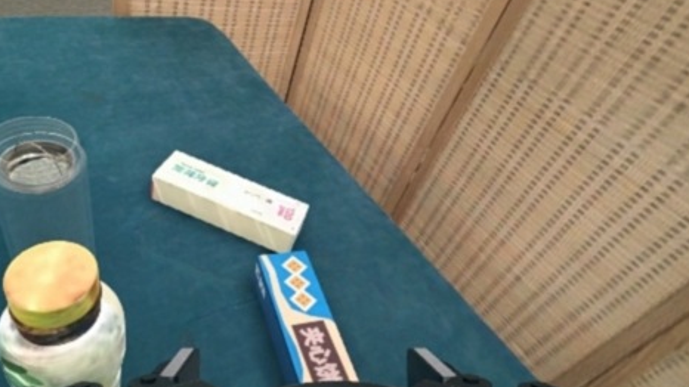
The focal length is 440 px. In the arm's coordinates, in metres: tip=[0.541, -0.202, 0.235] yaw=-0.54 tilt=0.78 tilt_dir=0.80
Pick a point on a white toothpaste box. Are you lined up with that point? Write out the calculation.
White toothpaste box: pixel (272, 231)
Where the gripper would land, going straight down: below the picture
Error right in the picture ≈ 0.024 m
Error up in the picture ≈ 0.260 m
Picture right, in the arm's axes = (cos(yaw), sin(yaw)) = (cos(-0.54), sin(-0.54)) = (0.858, -0.514)
Picture up, in the arm's axes = (-sin(yaw), cos(yaw)) = (0.514, 0.858)
Move = error right × picture right + error up × picture up = 0.024 × (0.858, -0.514) + 0.260 × (0.514, 0.858) = (0.154, 0.211) m
New position = tip + move = (0.541, -0.202) + (0.154, 0.211) = (0.695, 0.009) m
Distance to move = √(0.154² + 0.211²) = 0.261 m
Lined up (within 0.02 m)? 0.261 ≥ 0.02, so no
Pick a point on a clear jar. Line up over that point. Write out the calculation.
Clear jar: pixel (42, 191)
Where the gripper would land, going straight down: below the picture
Error right in the picture ≈ -0.167 m
Error up in the picture ≈ 0.138 m
Picture right, in the arm's axes = (cos(yaw), sin(yaw)) = (cos(-0.54), sin(-0.54)) = (0.858, -0.514)
Picture up, in the arm's axes = (-sin(yaw), cos(yaw)) = (0.514, 0.858)
Move = error right × picture right + error up × picture up = -0.167 × (0.858, -0.514) + 0.138 × (0.514, 0.858) = (-0.072, 0.204) m
New position = tip + move = (0.541, -0.202) + (-0.072, 0.204) = (0.469, 0.002) m
Distance to move = √((-0.072)² + 0.204²) = 0.216 m
Lined up already (within 0.02 m)? 0.216 ≥ 0.02, so no
